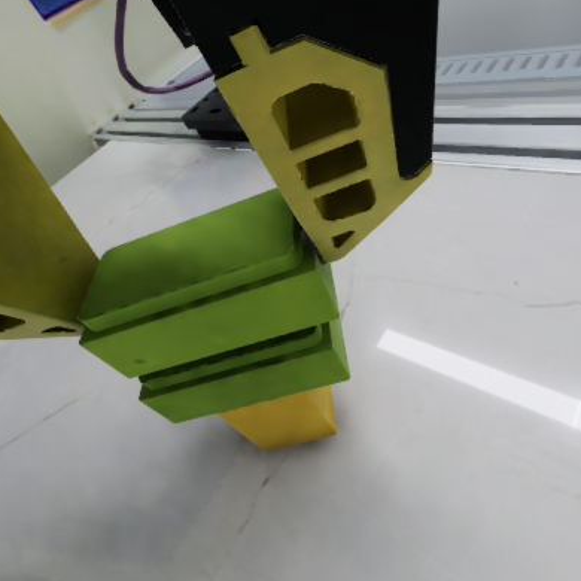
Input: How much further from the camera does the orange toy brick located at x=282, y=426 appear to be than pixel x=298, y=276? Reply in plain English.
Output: Roughly 0.058 m farther from the camera.
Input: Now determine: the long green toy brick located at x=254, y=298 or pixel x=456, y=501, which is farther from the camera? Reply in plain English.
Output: I'd go with pixel x=456, y=501.
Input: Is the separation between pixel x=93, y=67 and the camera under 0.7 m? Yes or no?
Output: Yes
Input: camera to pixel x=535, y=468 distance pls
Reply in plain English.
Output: It's about 0.122 m away.
